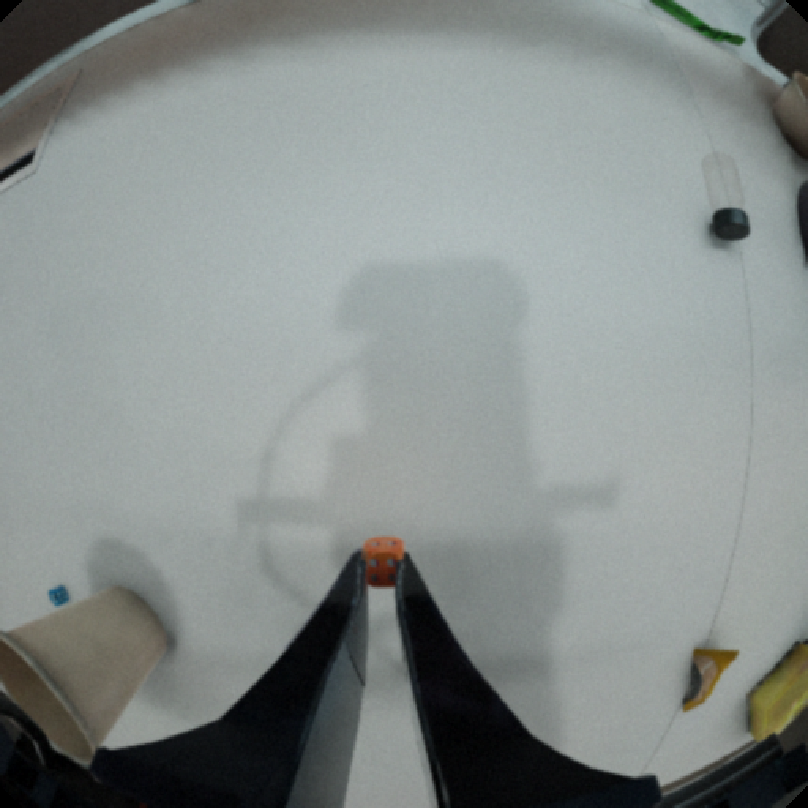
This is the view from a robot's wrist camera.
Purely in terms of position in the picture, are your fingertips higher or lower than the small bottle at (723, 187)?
Lower.
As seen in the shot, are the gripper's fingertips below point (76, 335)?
Yes.
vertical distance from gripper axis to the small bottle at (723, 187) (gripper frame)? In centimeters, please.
13.7 centimetres up.
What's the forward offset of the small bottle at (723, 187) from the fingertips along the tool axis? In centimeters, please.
~10.1 centimetres.
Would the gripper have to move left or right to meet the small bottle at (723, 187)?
Right.
